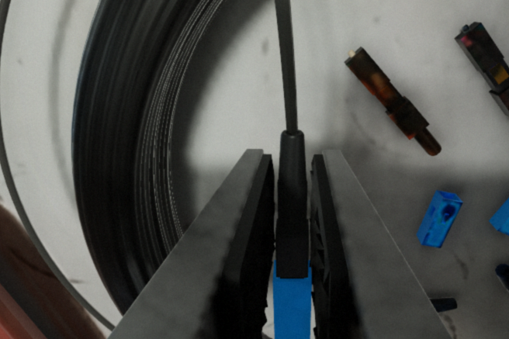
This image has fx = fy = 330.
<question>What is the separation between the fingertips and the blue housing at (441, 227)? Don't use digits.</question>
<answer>one hundred two millimetres</answer>
